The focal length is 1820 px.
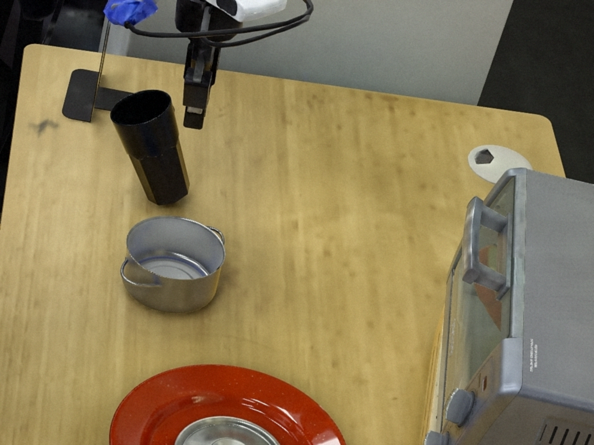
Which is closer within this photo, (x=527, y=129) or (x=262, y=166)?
(x=262, y=166)

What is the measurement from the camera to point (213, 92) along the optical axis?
2477mm

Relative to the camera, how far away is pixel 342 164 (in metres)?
2.405

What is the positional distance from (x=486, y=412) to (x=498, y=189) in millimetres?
366

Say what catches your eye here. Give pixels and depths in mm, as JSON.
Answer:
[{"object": "black metal bookend", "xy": [82, 105], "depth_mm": 2390}, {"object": "silver pot", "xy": [171, 270], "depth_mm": 2160}, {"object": "black plastic cup", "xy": [162, 184], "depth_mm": 2224}]

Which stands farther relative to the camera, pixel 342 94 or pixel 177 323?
pixel 342 94

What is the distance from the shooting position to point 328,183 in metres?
2.366

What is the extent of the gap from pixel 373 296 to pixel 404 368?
0.126 m

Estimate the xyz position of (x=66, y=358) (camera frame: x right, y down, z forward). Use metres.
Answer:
(-0.254, 0.150, 2.010)

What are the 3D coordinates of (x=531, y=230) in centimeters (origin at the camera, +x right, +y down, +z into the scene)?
(25.1, 0.8, 195.1)

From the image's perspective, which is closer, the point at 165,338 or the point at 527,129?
the point at 165,338

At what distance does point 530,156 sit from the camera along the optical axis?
2.509 m

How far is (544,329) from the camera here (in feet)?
5.972

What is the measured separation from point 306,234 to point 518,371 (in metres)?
0.564

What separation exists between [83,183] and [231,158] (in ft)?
0.693

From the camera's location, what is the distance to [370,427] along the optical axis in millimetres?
2019

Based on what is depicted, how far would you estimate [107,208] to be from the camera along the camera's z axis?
223.3 centimetres

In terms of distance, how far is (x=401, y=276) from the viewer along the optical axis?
2242 mm
